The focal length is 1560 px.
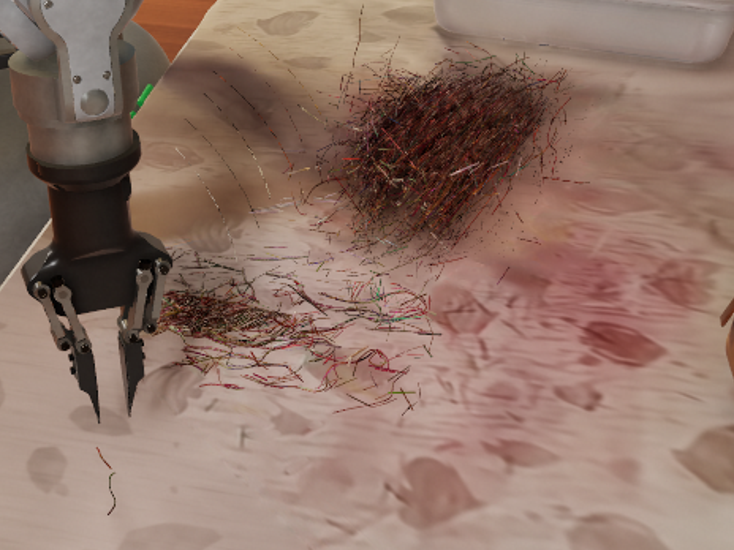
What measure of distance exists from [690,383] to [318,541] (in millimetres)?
314

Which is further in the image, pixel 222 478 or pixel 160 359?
pixel 160 359

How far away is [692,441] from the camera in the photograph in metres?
1.073

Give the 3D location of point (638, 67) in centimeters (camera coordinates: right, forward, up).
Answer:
(26.9, 156.9, 20.7)

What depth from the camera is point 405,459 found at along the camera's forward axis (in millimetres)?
1047

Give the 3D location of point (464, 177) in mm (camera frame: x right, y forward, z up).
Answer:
(81, 1318, 82)

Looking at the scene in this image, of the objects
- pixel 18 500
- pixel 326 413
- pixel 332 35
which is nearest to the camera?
pixel 18 500

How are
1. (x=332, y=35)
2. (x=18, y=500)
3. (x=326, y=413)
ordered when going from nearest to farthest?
(x=18, y=500) < (x=326, y=413) < (x=332, y=35)

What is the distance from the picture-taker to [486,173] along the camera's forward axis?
1.328m

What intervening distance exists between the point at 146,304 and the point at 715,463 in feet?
1.284

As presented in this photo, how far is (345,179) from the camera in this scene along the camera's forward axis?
1.361 m

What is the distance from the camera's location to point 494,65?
1565 millimetres

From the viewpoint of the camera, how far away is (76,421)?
106.8 cm

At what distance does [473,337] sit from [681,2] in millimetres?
505

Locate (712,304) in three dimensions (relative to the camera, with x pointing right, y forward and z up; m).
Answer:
(0.263, 1.215, -0.022)

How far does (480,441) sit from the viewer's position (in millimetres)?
1065

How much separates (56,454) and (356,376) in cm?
22.3

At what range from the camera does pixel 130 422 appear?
3.507ft

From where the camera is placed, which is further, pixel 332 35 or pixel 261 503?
pixel 332 35

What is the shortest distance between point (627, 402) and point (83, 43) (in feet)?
1.573

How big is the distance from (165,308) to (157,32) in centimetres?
124.7

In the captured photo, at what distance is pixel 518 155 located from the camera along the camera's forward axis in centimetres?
140.8

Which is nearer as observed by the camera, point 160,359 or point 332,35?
point 160,359
